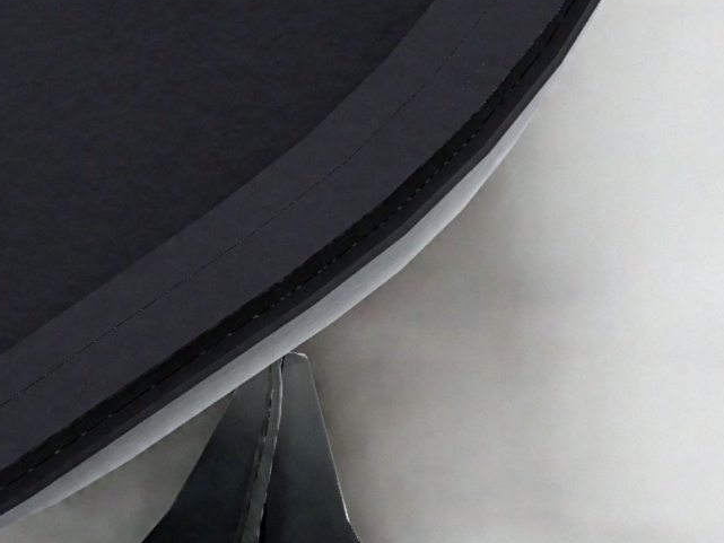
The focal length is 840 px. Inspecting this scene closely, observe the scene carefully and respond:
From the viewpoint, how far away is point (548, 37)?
0.06 meters

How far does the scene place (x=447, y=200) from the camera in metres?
0.07

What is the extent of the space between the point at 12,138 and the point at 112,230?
0.79 inches

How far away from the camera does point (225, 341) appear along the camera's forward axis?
62 millimetres

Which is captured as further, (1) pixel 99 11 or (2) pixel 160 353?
(1) pixel 99 11

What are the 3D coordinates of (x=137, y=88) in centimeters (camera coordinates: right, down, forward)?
(-3.0, -2.4, 11.2)

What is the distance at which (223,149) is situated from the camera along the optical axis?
10.8 cm

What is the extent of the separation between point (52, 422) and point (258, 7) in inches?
2.84

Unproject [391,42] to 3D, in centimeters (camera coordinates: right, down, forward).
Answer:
(0.4, -2.9, 10.8)

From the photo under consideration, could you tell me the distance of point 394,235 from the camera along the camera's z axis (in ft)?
0.20

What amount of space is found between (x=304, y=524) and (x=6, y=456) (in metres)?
0.03

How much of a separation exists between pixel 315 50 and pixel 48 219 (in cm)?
4.1

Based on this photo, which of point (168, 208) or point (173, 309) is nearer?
point (173, 309)

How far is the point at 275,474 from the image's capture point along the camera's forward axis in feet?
0.28

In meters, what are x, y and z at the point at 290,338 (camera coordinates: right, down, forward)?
(-0.006, 0.006, 0.072)

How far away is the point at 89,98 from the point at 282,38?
2.7 centimetres

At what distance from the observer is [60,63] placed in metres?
0.11

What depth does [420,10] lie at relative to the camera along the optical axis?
0.353 ft

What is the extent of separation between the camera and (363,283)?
0.232 ft

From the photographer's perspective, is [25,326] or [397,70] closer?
[397,70]

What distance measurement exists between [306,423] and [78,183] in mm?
45
